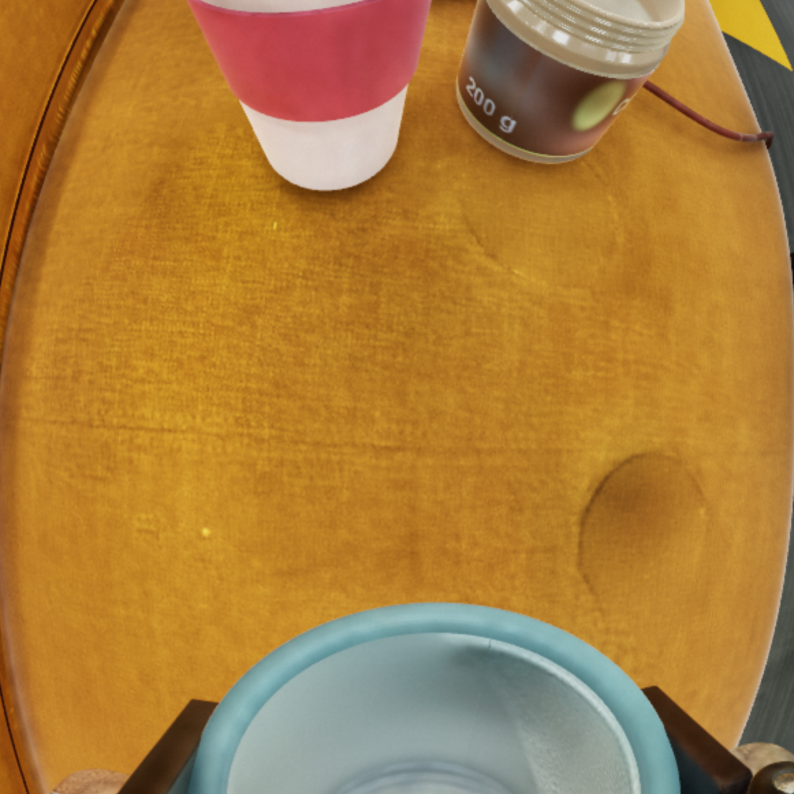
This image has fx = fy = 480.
The cylindrical container seen at (570,33) is located 217 mm from the end effector's fingertips.
